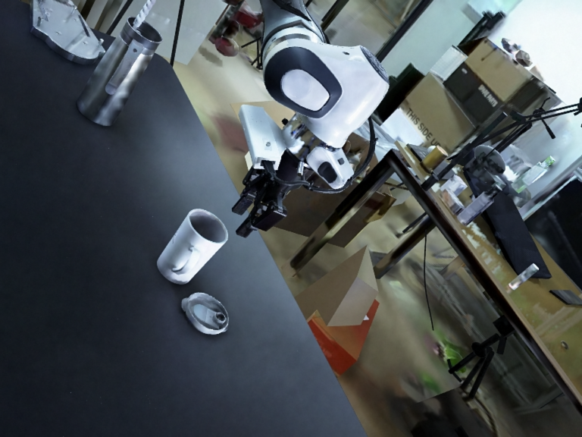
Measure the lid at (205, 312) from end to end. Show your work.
True span ≈ 8.9 cm
Endpoints: (195, 292), (217, 333)
Apparent span = sqrt((217 - 195)^2 + (333 - 292)^2) = 47 px
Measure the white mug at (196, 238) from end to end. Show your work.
True span ≈ 14.6 cm
Endpoints: (162, 274), (217, 217)
Apparent span = sqrt((217 - 162)^2 + (274 - 217)^2) = 79 px
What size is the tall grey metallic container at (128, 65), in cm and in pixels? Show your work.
True span ≈ 24.6 cm
Endpoints: (89, 120), (149, 23)
Apparent span = sqrt((149 - 89)^2 + (120 - 23)^2) = 114 px
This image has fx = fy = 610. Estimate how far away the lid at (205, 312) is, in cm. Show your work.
Depth = focal length * true span / apparent span = 610 * 8.9 / 47 = 115.5 cm
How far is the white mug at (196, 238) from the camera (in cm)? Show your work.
Depth = focal length * true span / apparent span = 610 * 14.6 / 79 = 112.7 cm
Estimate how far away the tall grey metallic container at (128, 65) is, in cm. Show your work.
Depth = focal length * true span / apparent span = 610 * 24.6 / 114 = 131.6 cm
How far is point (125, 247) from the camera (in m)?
1.119
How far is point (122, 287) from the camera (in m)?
1.043
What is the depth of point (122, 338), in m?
0.965
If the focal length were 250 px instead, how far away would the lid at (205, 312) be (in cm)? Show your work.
Depth = focal length * true span / apparent span = 250 * 8.9 / 47 = 47.3 cm
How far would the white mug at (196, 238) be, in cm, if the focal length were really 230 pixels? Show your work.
Depth = focal length * true span / apparent span = 230 * 14.6 / 79 = 42.5 cm
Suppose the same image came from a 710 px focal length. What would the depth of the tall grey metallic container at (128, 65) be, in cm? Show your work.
Depth = focal length * true span / apparent span = 710 * 24.6 / 114 = 153.2 cm
